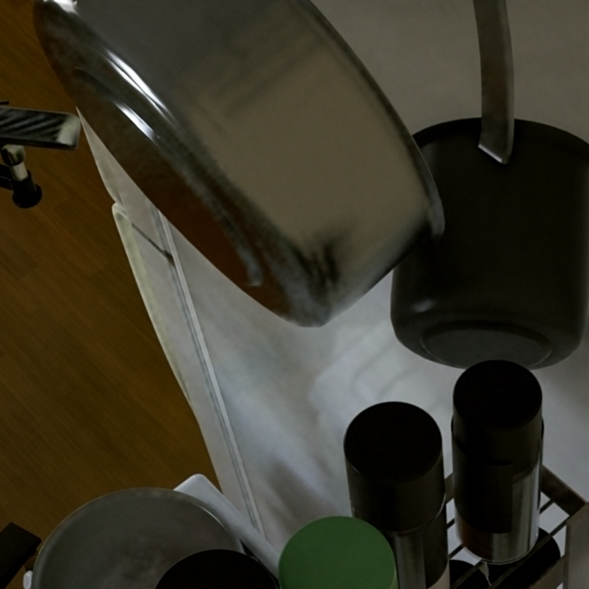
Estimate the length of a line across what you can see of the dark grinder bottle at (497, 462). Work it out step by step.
True size ≈ 4.5 cm
Opposite edges: (452, 462), (542, 462)
Size in the image = 542 - 452 = 90 px
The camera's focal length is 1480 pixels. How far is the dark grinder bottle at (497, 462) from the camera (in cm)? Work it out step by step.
Distance = focal length * true size / size in the image = 1480 * 4.5 / 90 = 74.0 cm
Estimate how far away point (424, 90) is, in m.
1.016
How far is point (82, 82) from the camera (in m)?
0.752
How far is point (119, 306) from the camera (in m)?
3.086
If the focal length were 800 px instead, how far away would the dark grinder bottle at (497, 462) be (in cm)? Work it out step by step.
Distance = focal length * true size / size in the image = 800 * 4.5 / 90 = 40.0 cm
